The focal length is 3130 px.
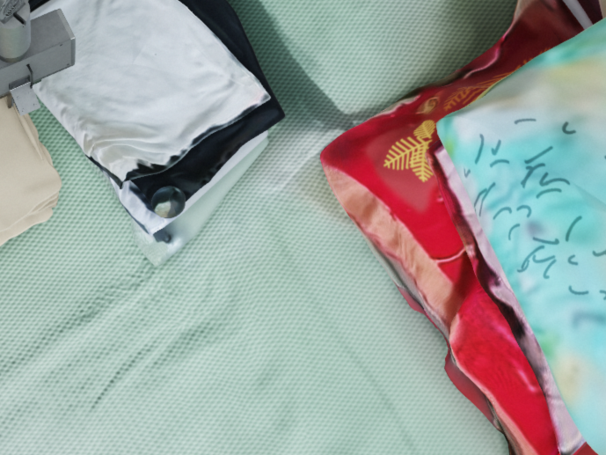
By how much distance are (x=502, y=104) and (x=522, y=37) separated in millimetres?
312

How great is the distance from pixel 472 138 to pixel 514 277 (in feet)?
0.567

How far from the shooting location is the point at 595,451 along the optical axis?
3.856 meters

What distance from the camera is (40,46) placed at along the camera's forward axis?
3747 mm

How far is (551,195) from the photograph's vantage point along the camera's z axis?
3698 millimetres

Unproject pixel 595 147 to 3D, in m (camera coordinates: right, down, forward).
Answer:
(0.346, -0.095, 3.718)

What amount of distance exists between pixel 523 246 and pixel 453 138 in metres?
0.162

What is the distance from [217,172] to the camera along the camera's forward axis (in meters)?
3.887

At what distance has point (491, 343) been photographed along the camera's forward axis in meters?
3.834

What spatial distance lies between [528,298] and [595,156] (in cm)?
18.7

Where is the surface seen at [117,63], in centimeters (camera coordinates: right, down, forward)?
(-23.4, -20.6, 393.9)

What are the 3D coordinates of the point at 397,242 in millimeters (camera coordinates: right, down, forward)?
(119, 19, 3914)

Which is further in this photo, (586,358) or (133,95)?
(133,95)

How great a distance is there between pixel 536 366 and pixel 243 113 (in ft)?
1.599

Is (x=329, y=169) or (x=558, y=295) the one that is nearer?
(x=558, y=295)

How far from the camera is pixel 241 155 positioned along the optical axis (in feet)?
12.893

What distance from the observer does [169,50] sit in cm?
394.0

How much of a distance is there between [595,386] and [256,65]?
2.079 ft

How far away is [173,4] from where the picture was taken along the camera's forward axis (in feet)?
12.963

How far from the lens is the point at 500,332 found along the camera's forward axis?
3.834m
